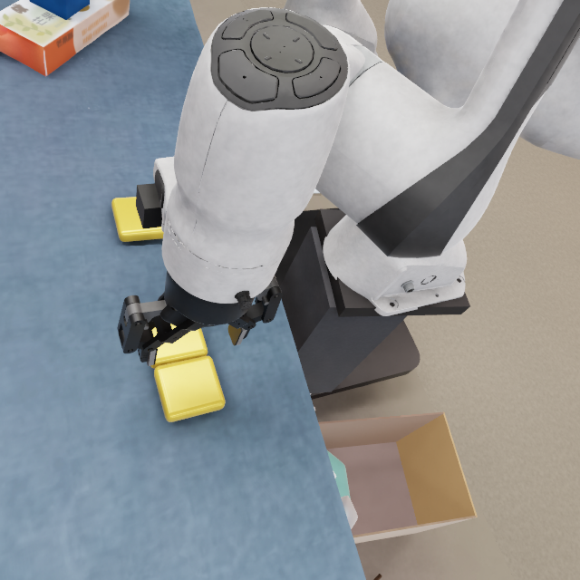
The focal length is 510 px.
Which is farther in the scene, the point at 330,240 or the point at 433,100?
the point at 330,240

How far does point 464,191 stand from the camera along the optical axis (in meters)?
0.300

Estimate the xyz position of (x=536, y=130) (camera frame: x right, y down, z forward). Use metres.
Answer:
(0.224, -0.146, 0.463)

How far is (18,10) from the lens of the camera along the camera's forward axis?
2.495 feet

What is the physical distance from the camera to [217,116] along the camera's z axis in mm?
247

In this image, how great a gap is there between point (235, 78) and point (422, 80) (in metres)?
0.293

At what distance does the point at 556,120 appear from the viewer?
17.52 inches

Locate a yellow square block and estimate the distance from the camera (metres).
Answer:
(183, 383), 0.564 metres

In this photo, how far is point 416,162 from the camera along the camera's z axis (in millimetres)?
303

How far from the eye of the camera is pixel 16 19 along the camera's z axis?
74.9 cm

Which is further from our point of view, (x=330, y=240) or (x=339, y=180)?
(x=330, y=240)

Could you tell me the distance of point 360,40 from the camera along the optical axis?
0.934 m

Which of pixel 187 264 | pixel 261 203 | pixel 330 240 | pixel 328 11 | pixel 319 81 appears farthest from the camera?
pixel 328 11

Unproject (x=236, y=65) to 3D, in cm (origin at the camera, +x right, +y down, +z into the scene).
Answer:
(-2.6, -10.6, 24.1)

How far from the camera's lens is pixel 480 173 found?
29.8 cm

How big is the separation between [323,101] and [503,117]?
0.111 meters

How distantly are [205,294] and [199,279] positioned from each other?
0.017 metres
